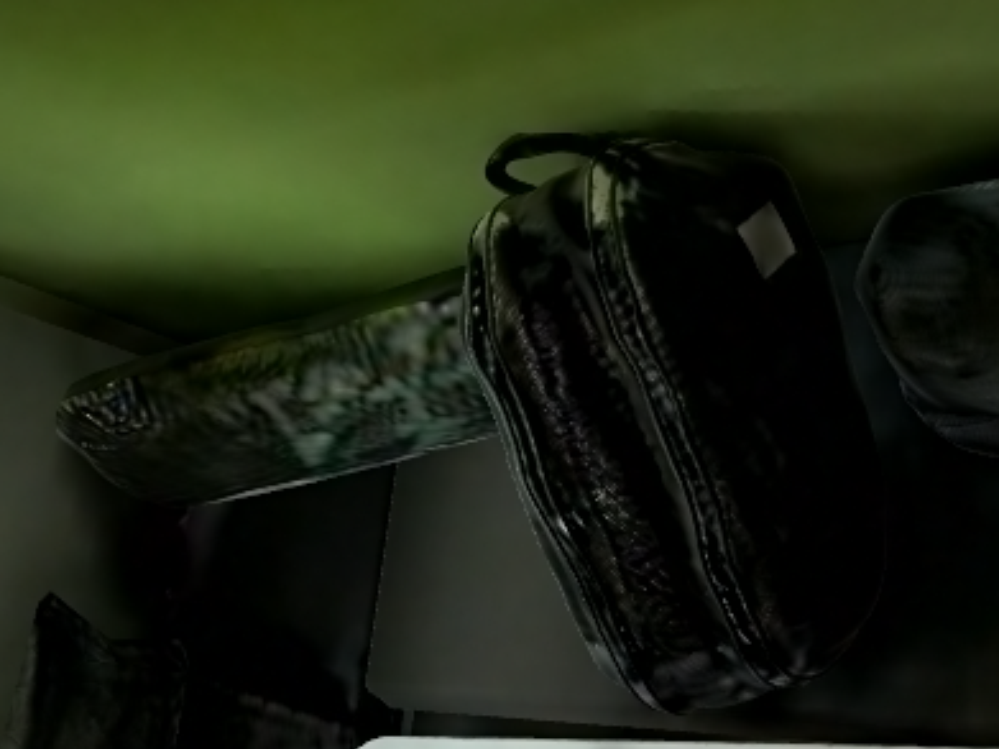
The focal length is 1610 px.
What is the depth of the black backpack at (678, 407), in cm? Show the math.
Real size ≈ 57.1 cm
Endpoints: (588, 136), (772, 687)
Apparent size = √((772 - 588)² + (687 - 136)²) = 581 px
Depth = focal length · real size / apparent size = 1610 · 57.1 / 581 = 158.2 cm
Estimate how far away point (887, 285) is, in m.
1.518
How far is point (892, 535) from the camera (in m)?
1.654
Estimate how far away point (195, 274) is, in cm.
218.4
